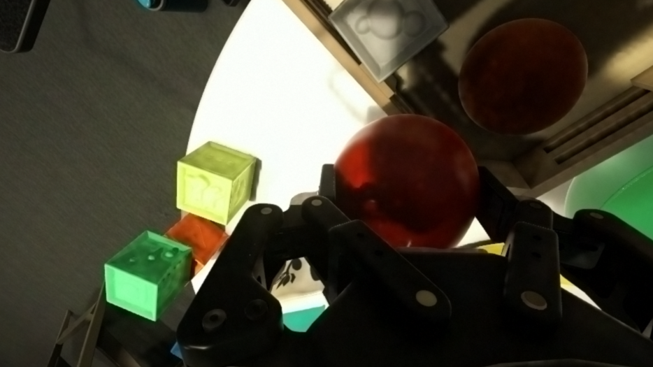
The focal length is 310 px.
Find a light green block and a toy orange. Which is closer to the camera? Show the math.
Light green block: pixel (228, 177), depth: about 27.7 cm
Toy orange: pixel (539, 66), depth: about 17.1 cm
Compare the depths: 17.1 < 27.7
Closer: toy orange
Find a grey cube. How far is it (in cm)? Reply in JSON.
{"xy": [393, 16], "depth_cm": 18.9}
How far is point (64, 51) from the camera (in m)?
1.155
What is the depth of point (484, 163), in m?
0.262
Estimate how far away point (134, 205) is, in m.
1.462
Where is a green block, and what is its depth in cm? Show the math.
Pixel: (147, 272)
Endpoints: (111, 258), (183, 288)
Apparent size = sqrt((183 - 111)^2 + (288 - 258)^2) = 78 px
Real size: about 8.0 cm
Distance from the camera = focal length * real size / apparent size = 310 * 8.0 / 78 = 31.8 cm
